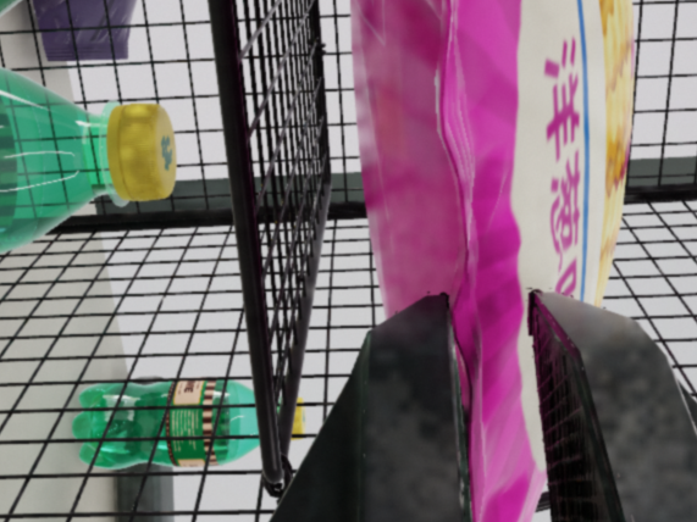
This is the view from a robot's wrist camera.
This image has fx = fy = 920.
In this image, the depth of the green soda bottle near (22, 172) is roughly 26.4 cm.
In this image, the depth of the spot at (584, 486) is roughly 6.9 cm.
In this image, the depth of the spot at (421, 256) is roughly 12.1 cm.
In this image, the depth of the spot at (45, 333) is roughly 58.4 cm.
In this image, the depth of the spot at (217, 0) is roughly 13.0 cm.
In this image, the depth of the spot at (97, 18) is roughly 58.9 cm.
